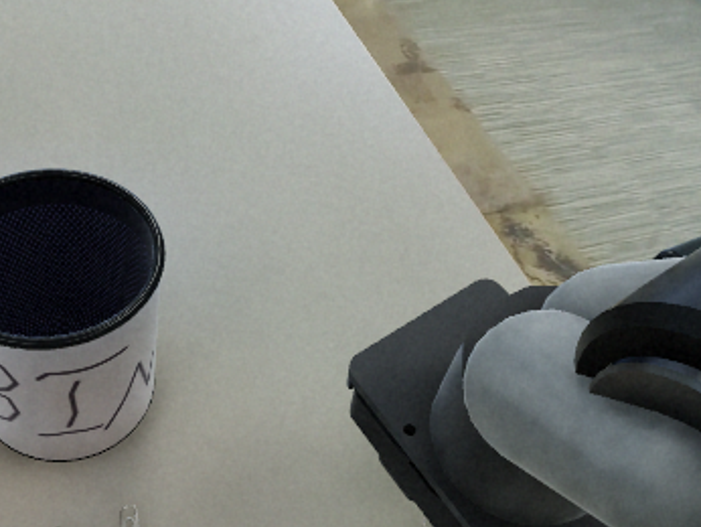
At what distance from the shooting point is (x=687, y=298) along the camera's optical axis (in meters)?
0.12

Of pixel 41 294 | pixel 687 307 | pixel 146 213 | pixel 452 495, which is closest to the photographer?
pixel 687 307

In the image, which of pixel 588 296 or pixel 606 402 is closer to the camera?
pixel 606 402

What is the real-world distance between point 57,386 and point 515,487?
6.13 inches

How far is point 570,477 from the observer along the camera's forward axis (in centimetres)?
13.1

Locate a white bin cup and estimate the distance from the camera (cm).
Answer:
[21, 286], 29.6 cm

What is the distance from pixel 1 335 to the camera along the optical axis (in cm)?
20.6

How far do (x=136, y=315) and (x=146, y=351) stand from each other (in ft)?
0.12

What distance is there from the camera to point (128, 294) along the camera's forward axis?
1.008 ft

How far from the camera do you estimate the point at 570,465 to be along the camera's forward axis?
130mm

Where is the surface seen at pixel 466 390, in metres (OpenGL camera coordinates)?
(0.027, -0.032, -0.176)

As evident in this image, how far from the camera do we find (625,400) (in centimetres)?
12.8

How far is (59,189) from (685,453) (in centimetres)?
23.4

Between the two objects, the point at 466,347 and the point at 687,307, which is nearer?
the point at 687,307

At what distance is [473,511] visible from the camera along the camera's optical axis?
0.21 m

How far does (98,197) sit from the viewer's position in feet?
0.88

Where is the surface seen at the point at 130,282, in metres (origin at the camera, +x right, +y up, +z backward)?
(-0.102, -0.009, -0.299)

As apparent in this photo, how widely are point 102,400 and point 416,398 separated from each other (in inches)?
4.76
